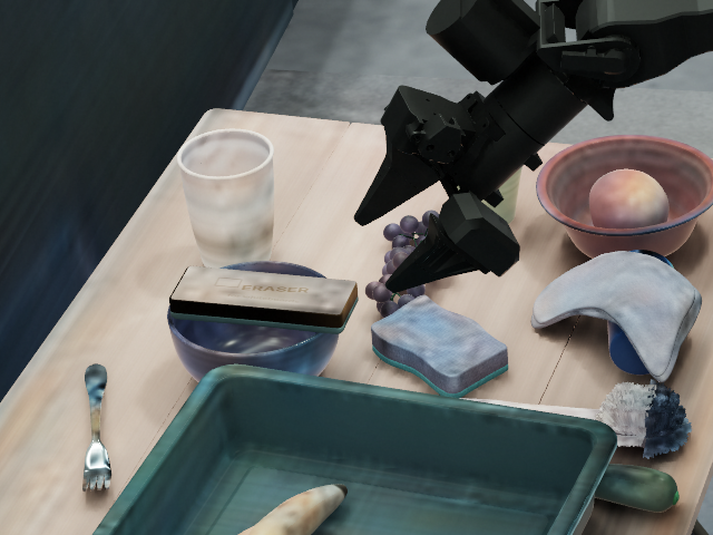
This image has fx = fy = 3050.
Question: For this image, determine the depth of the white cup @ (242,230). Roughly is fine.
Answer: 2.7 metres or so.

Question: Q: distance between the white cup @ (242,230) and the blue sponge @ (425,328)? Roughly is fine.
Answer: Roughly 0.2 metres.

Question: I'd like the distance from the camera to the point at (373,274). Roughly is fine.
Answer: Maybe 2.7 metres.

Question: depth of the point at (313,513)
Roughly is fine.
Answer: Somewhere near 2.4 metres.

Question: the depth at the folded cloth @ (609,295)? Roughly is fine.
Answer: 2.5 metres.

